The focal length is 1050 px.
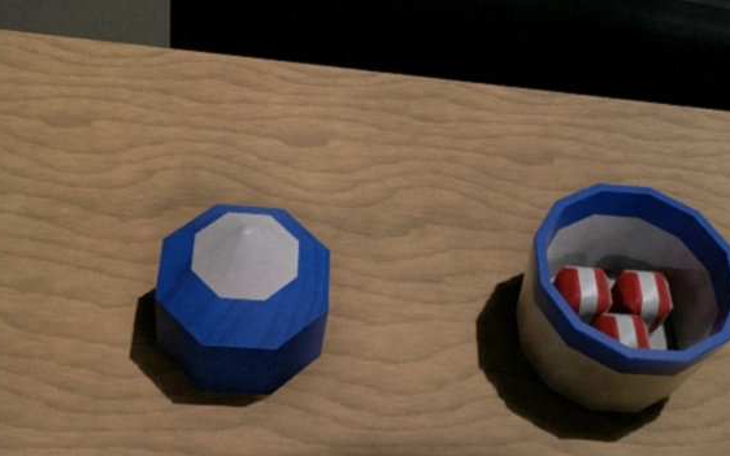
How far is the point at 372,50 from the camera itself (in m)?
0.545

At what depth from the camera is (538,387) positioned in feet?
0.822

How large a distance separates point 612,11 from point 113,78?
29.9 centimetres

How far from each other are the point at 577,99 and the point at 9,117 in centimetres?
16.1

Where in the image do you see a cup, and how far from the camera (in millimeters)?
(622, 218), 257 millimeters

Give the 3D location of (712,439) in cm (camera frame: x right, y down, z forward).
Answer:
(8.2, 5.0, 24.8)

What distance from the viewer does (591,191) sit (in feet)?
0.819

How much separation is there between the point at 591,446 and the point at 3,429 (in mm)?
132

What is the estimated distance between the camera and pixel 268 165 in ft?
0.923

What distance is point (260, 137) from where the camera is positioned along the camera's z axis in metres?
0.287

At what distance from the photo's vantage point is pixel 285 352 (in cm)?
22.9

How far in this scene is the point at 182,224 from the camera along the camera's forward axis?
0.874 feet

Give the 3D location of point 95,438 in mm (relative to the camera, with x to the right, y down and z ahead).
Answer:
(-59, 46, 229)

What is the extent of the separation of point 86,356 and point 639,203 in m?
0.135

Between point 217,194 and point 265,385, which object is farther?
point 217,194

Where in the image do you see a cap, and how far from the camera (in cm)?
(237,290), 22.2 cm

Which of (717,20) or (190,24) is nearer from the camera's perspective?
(717,20)

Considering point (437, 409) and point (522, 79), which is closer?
point (437, 409)

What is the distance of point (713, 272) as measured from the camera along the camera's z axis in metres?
0.248
